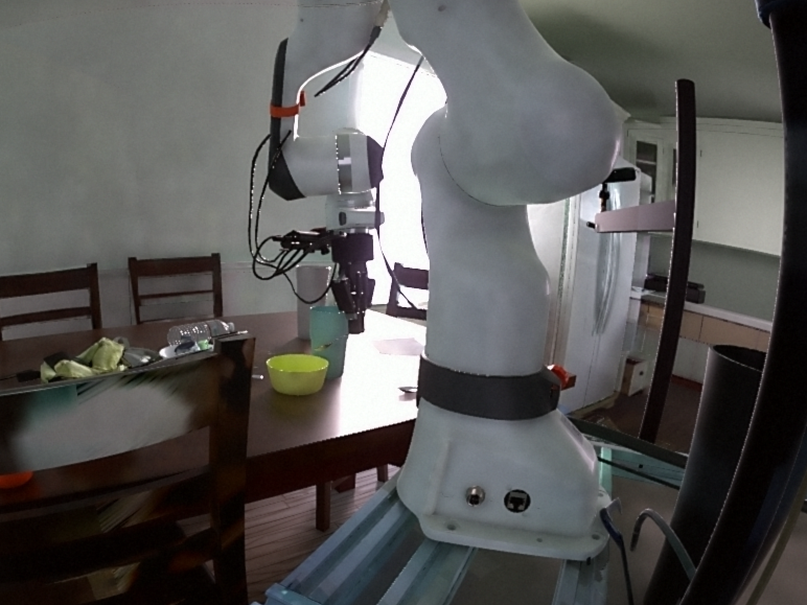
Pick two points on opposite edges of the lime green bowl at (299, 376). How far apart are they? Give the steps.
Real size ≈ 10.6 cm
Edges: (269, 374), (326, 374)
Size in the image = 326 - 269 = 57 px
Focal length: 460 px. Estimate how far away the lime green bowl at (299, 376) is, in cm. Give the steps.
Distance = focal length × real size / size in the image = 460 × 10.6 / 57 = 85.5 cm
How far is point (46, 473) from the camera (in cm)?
50.9
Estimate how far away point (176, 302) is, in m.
1.925
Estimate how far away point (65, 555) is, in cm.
72.6
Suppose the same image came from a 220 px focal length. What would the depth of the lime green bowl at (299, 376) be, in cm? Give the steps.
Distance = focal length × real size / size in the image = 220 × 10.6 / 57 = 40.9 cm
